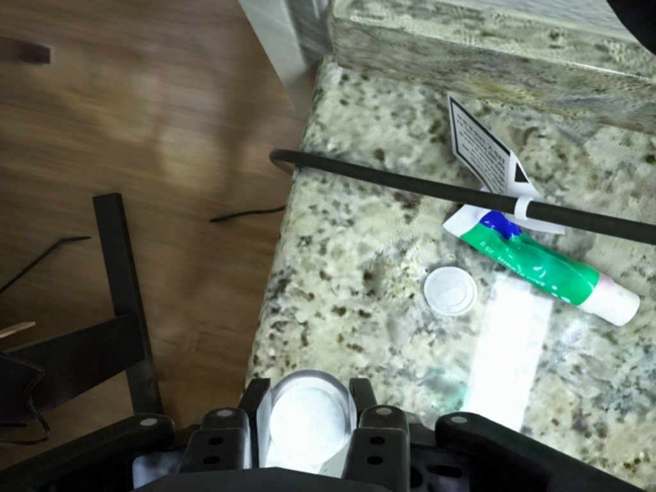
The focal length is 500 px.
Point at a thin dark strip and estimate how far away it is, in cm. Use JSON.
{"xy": [22, 273], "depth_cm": 117.2}
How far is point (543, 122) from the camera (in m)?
0.32
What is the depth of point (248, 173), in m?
1.17
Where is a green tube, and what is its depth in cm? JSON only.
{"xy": [584, 285], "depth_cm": 29.3}
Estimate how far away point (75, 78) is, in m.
1.20
